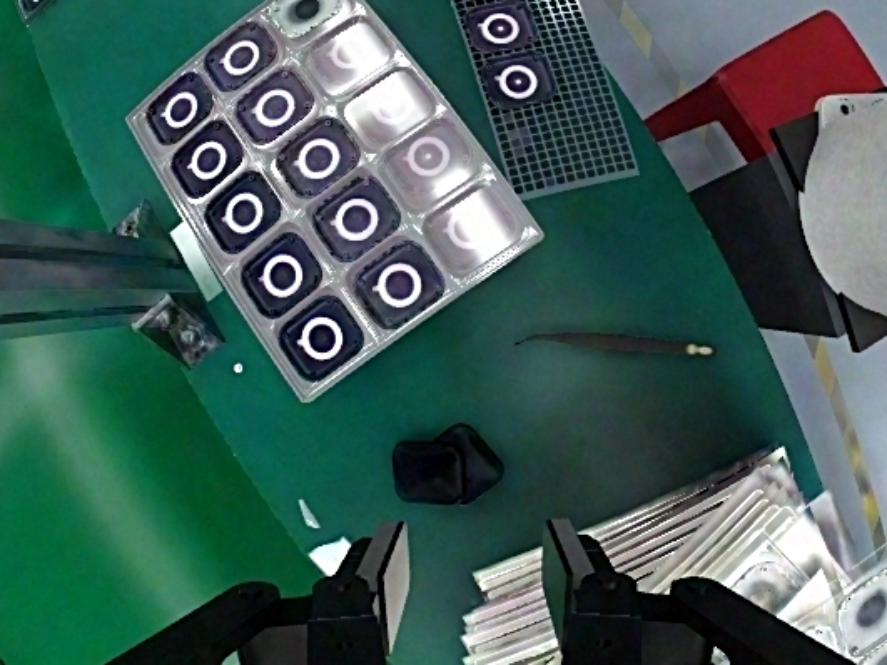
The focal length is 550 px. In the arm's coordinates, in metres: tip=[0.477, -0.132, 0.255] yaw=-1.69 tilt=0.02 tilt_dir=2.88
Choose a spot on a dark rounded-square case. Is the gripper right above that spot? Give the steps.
Dark rounded-square case: pixel (505, 29)
Going straight down, the gripper lands at: (475, 415)
Offset right in the image ≈ 0.024 m
Offset up in the image ≈ 0.250 m
Image right, in the arm's axes = (cos(yaw), sin(yaw)) = (cos(-1.69), sin(-1.69)) = (-0.119, -0.993)
Image up, in the arm's axes = (-sin(yaw), cos(yaw)) = (0.993, -0.119)
Move = offset right × image right + offset up × image up = 0.024 × (-0.119, -0.993) + 0.250 × (0.993, -0.119) = (0.245, -0.054) m
New position = tip + move = (0.477, -0.132) + (0.245, -0.054) = (0.722, -0.186) m
Length of the move = √(0.245² + (-0.054)²) = 0.251 m
Lined up (within 0.02 m)? 0.251 ≥ 0.02, so no
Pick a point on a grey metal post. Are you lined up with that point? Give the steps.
Grey metal post: pixel (64, 283)
Going straight down, the gripper lands at: (475, 415)
Offset right in the image ≈ -0.183 m
Offset up in the image ≈ 0.090 m
Image right, in the arm's axes = (cos(yaw), sin(yaw)) = (cos(-1.69), sin(-1.69)) = (-0.119, -0.993)
Image up, in the arm's axes = (-sin(yaw), cos(yaw)) = (0.993, -0.119)
Move = offset right × image right + offset up × image up = -0.183 × (-0.119, -0.993) + 0.090 × (0.993, -0.119) = (0.111, 0.171) m
New position = tip + move = (0.477, -0.132) + (0.111, 0.171) = (0.588, 0.039) m
Length of the move = √(0.111² + 0.171²) = 0.204 m
Lined up (within 0.02 m)? 0.204 ≥ 0.02, so no
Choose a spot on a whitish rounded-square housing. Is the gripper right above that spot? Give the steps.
Whitish rounded-square housing: pixel (294, 9)
Going straight down, the gripper lands at: (475, 415)
Offset right in the image ≈ -0.102 m
Offset up in the image ≈ 0.256 m
Image right, in the arm's axes = (cos(yaw), sin(yaw)) = (cos(-1.69), sin(-1.69)) = (-0.119, -0.993)
Image up, in the arm's axes = (-sin(yaw), cos(yaw)) = (0.993, -0.119)
Move = offset right × image right + offset up × image up = -0.102 × (-0.119, -0.993) + 0.256 × (0.993, -0.119) = (0.266, 0.071) m
New position = tip + move = (0.477, -0.132) + (0.266, 0.071) = (0.743, -0.061) m
Length of the move = √(0.266² + 0.071²) = 0.275 m
Lined up (within 0.02 m)? 0.275 ≥ 0.02, so no
